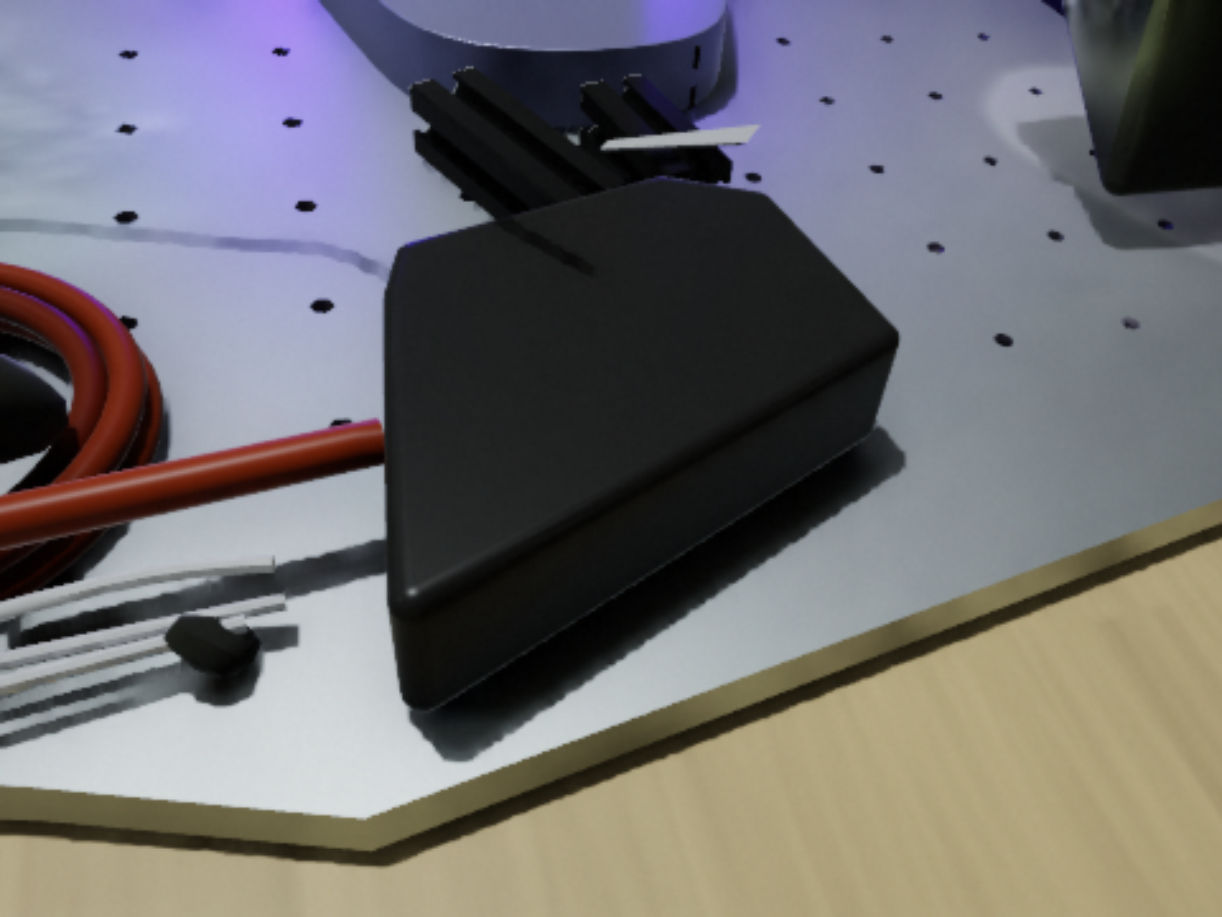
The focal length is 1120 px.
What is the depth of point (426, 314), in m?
0.211
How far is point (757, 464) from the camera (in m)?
0.218
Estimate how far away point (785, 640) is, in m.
0.212
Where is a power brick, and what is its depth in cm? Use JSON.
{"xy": [614, 462], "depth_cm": 19.2}
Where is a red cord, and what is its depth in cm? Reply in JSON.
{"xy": [11, 533], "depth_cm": 17.3}
